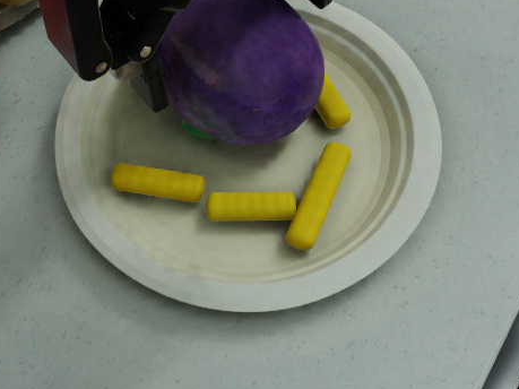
Measured across, the yellow toy chip at (136, 178) comes to 1.3cm.
The longest side of the yellow toy chip at (136, 178) is approximately 4.3cm.
